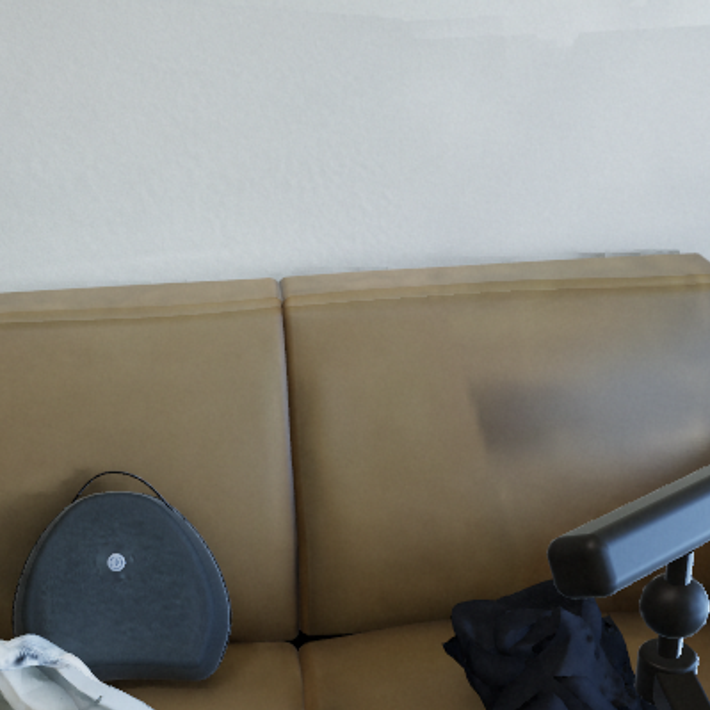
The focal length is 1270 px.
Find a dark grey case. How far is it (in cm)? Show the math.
Location: (139, 556)
Endpoints: (39, 538), (229, 633)
Apparent span = √((229 - 39)² + (633 - 538)²) = 212 px
Real span ≈ 26.3 cm
Depth = focal length · real span / apparent span = 1270 · 26.3 / 212 = 157.6 cm
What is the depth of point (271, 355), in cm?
162.7
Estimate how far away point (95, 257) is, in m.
1.730
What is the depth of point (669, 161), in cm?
168.6
